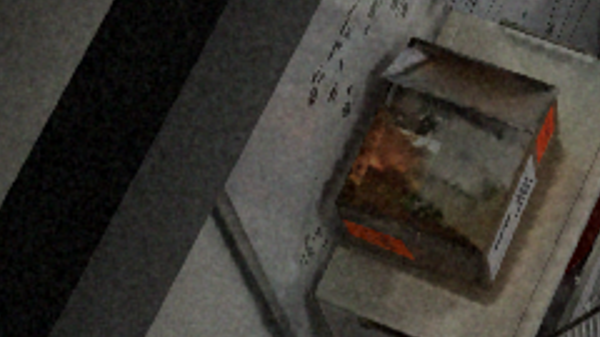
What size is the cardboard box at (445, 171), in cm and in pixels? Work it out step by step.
Physical size: about 29.3 cm
Opposite edges: (411, 266), (485, 62)
Size in pixels = sqrt((485 - 411)^2 + (266 - 62)^2) = 217 px
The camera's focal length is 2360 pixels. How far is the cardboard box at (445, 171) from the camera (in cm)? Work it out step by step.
Depth = focal length * physical size / size in pixels = 2360 * 29.3 / 217 = 318.7 cm
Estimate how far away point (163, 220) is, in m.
1.53
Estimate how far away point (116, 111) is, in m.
1.47
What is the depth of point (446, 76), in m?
3.10
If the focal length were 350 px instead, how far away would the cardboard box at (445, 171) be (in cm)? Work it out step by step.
Depth = focal length * physical size / size in pixels = 350 * 29.3 / 217 = 47.3 cm
